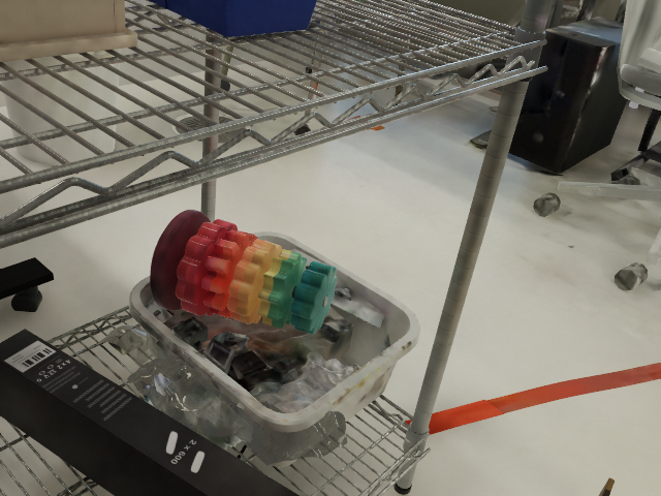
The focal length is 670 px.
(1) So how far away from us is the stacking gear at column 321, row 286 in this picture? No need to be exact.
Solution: Roughly 91 centimetres.
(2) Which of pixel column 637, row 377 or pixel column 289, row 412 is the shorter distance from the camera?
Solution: Closer: pixel column 289, row 412
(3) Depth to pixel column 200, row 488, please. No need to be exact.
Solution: Roughly 74 centimetres.
